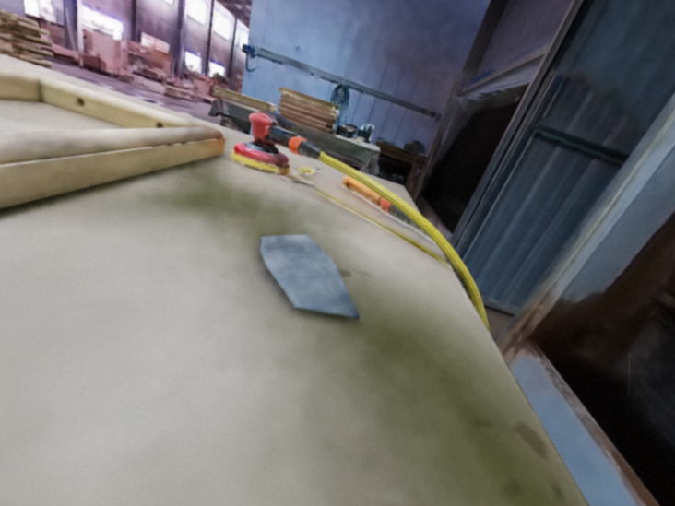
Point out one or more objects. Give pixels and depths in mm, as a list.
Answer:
- flat blue-grey sheet (309, 268): 214 mm
- yellow air hose (337, 165): 392 mm
- red air orbital sander (249, 152): 461 mm

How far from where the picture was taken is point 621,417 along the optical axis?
99.3 centimetres

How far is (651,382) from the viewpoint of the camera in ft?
3.220

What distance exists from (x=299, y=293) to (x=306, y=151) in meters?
0.290

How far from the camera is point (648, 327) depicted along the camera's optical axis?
0.983 meters

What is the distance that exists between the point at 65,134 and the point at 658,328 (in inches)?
59.01

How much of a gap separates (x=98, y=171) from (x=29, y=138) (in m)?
0.051

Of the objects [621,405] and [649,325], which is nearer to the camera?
[649,325]

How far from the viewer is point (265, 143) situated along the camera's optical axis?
0.480 m

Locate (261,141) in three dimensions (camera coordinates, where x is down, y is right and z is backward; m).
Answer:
(-0.189, -0.130, -0.477)

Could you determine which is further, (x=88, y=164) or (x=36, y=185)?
(x=88, y=164)

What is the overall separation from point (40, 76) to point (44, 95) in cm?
2.9

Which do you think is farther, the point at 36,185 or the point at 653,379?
the point at 653,379

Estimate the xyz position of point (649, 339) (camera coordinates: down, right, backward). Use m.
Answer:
(0.291, 1.045, -0.976)

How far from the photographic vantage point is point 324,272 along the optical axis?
0.216 meters

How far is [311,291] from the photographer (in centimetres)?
18.8

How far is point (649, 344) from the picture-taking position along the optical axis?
3.198 feet

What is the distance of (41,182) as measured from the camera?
19.4 centimetres
